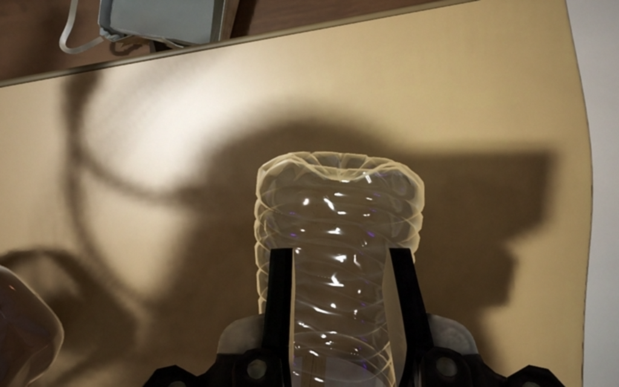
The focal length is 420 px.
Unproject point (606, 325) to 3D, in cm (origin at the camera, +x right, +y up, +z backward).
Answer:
(16.3, -7.2, -22.9)

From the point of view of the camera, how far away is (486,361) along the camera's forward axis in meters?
0.231

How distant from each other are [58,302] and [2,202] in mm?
53

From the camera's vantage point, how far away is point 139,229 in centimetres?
19.6

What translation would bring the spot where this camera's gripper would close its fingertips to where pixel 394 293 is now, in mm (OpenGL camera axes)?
(16, -5, 18)

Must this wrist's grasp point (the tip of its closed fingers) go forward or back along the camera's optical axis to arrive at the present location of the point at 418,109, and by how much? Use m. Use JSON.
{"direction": "forward", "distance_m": 0.052}

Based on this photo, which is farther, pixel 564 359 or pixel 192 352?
pixel 564 359

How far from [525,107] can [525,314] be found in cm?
11.0

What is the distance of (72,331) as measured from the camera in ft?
0.671

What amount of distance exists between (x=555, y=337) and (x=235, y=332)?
0.657 feet

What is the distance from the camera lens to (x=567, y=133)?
0.205 m

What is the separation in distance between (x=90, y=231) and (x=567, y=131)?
234 mm

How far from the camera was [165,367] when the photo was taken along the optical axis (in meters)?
0.099

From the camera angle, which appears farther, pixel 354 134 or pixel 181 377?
pixel 354 134

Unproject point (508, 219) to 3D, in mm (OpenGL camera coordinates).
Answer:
(101, -13, -212)

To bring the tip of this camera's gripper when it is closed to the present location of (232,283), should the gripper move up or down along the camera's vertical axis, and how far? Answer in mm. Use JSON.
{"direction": "down", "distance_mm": 19}

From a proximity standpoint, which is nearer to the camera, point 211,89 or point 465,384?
point 465,384

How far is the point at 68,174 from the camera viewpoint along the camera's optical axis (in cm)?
18.7

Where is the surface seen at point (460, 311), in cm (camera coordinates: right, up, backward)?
(8.0, -6.3, -22.2)

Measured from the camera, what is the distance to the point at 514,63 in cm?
19.5

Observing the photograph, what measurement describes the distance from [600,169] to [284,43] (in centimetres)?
16.8

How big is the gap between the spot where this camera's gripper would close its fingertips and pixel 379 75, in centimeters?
9.4

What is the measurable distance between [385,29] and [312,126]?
54 millimetres

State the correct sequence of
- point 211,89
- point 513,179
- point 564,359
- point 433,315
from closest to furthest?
1. point 433,315
2. point 211,89
3. point 513,179
4. point 564,359

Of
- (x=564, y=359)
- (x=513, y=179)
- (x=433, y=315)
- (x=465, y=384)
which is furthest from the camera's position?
(x=564, y=359)

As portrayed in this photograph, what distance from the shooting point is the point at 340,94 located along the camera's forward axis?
0.191 meters

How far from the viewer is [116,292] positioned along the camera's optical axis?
202 mm
